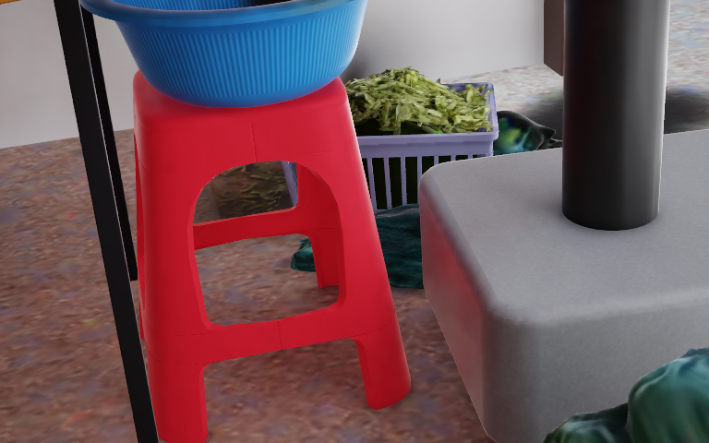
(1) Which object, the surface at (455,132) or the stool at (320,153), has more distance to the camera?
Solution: the surface at (455,132)
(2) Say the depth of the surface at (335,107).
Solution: about 1.48 metres
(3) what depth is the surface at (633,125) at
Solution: about 1.44 metres
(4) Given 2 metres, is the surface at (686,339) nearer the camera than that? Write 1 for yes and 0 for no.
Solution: 1
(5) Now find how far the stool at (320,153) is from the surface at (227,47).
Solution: about 0.20 metres
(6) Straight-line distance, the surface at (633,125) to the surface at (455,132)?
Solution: about 0.67 metres
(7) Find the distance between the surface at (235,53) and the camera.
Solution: about 1.38 metres
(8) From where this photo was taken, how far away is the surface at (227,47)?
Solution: about 1.37 metres
